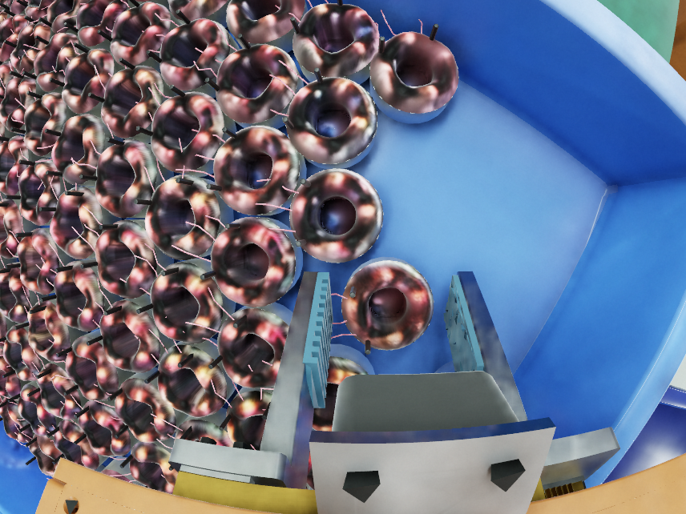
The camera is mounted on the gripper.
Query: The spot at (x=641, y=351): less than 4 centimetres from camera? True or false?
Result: False
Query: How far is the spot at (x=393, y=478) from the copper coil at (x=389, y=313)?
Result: ~12 centimetres
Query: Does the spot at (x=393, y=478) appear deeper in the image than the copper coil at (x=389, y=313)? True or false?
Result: False
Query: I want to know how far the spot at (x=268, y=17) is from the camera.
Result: ~12 centimetres
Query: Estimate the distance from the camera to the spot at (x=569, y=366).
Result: ~12 centimetres
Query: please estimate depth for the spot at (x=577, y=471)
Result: ~6 centimetres
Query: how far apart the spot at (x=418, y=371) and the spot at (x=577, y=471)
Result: ~10 centimetres
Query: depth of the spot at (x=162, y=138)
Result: ~13 centimetres
